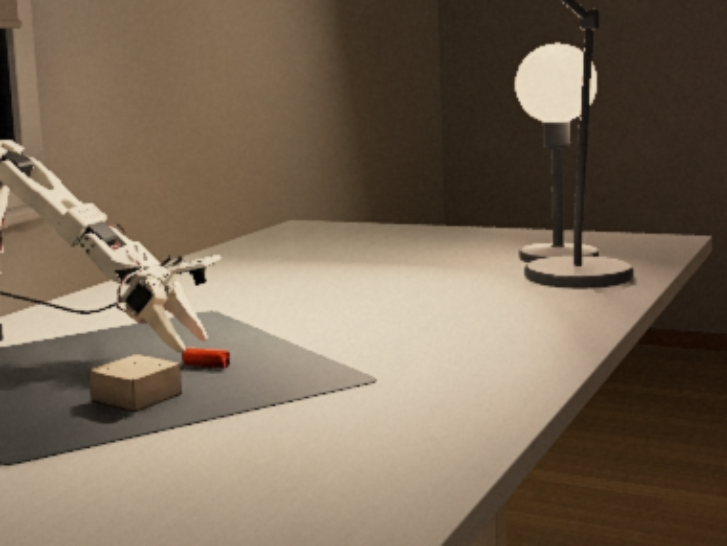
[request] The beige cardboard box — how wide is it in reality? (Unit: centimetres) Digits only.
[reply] 9
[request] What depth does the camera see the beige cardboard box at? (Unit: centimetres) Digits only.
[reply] 108
